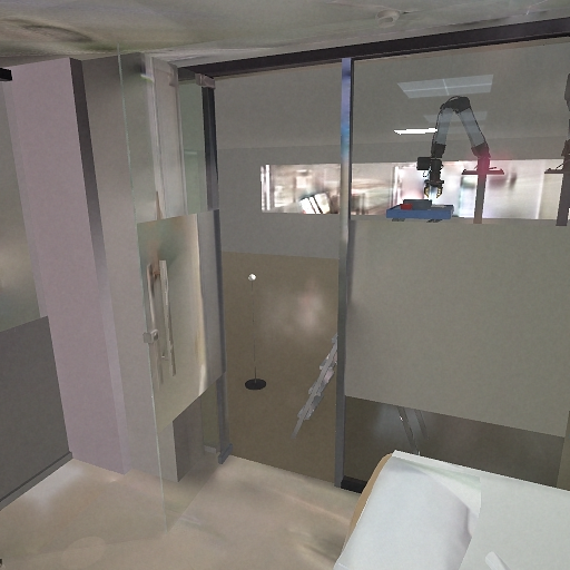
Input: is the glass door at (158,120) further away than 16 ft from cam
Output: No
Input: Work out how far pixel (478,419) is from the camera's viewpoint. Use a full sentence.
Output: The depth of pixel (478,419) is 7.4 ft.
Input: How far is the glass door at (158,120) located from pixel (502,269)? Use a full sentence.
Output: The actual distance between the glass door at (158,120) and pixel (502,269) is close to 5.8 ft.
